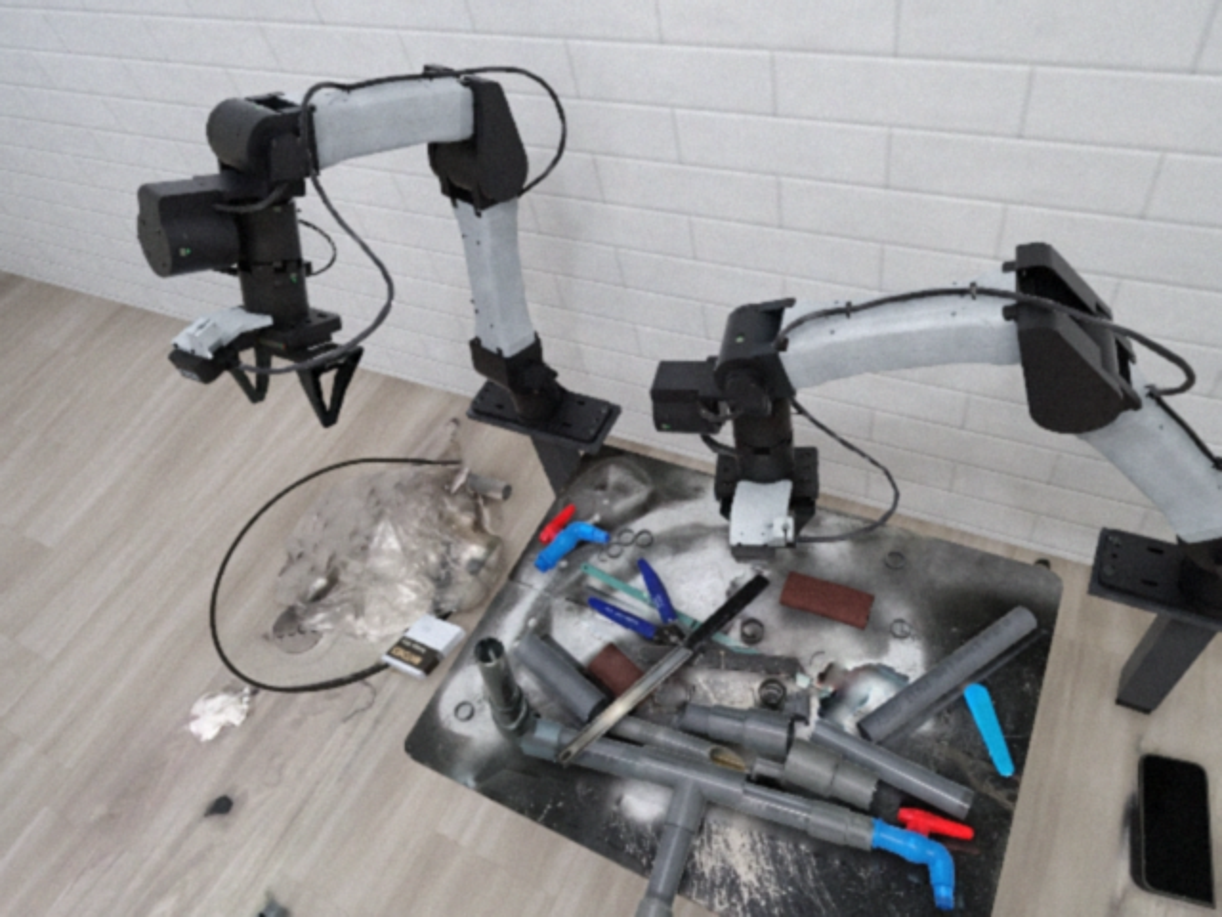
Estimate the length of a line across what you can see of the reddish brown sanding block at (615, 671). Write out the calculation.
Actual size ≈ 5.5 cm
Edges: (597, 653), (631, 687)
Apparent size = √((631 - 597)² + (687 - 653)²) = 48 px
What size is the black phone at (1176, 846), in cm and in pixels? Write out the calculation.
Actual size ≈ 15.6 cm
Edges: (1173, 758), (1178, 899)
Apparent size = √((1178 - 1173)² + (899 - 758)²) = 141 px
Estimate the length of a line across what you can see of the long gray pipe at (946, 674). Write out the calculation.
Actual size ≈ 21.9 cm
Edges: (862, 735), (1032, 613)
Apparent size = √((1032 - 862)² + (735 - 613)²) = 209 px
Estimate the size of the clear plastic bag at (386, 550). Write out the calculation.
Actual size ≈ 37.1 cm
Edges: (275, 588), (486, 517)
Apparent size = √((486 - 275)² + (588 - 517)²) = 223 px
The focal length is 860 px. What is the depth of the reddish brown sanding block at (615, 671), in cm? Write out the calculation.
Depth = focal length · actual size / apparent size = 860 · 5.5 / 48 = 98.5 cm
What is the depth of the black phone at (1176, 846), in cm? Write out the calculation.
Depth = focal length · actual size / apparent size = 860 · 15.6 / 141 = 95.1 cm
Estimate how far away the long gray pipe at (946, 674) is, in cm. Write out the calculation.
Depth = focal length · actual size / apparent size = 860 · 21.9 / 209 = 90.1 cm
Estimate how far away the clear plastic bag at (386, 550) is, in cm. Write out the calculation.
Depth = focal length · actual size / apparent size = 860 · 37.1 / 223 = 143.1 cm
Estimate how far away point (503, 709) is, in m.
0.839
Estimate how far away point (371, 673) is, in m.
1.310
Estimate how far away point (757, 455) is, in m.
0.818
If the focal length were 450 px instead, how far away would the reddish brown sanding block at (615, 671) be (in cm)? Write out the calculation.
Depth = focal length · actual size / apparent size = 450 · 5.5 / 48 = 51.6 cm
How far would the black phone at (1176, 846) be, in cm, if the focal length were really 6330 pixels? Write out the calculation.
Depth = focal length · actual size / apparent size = 6330 · 15.6 / 141 = 700.3 cm
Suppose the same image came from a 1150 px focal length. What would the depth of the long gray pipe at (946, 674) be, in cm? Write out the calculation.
Depth = focal length · actual size / apparent size = 1150 · 21.9 / 209 = 120.5 cm
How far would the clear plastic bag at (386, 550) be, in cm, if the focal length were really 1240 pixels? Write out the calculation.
Depth = focal length · actual size / apparent size = 1240 · 37.1 / 223 = 206.3 cm
